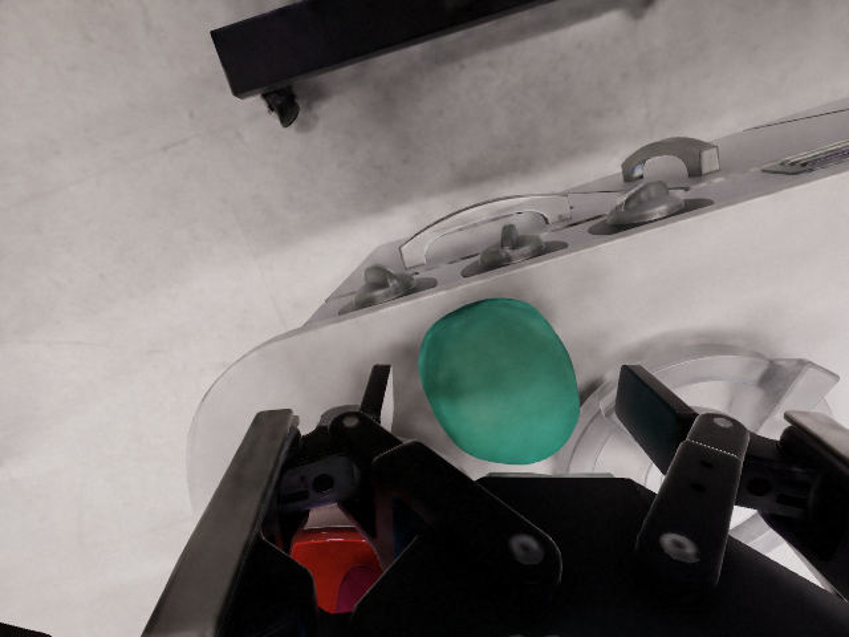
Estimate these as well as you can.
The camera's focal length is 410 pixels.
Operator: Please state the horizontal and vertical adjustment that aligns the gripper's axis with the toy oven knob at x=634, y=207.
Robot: That's 3.1 in right and 2.4 in up.
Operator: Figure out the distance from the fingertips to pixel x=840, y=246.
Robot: I'd put it at 6.3 in.
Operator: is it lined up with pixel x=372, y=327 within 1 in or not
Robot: no
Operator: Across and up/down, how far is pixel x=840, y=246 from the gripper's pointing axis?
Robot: The gripper should go 5.9 in right and 1.9 in up.
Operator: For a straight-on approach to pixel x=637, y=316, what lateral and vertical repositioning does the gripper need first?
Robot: Correction is 2.6 in right and 0.6 in up.
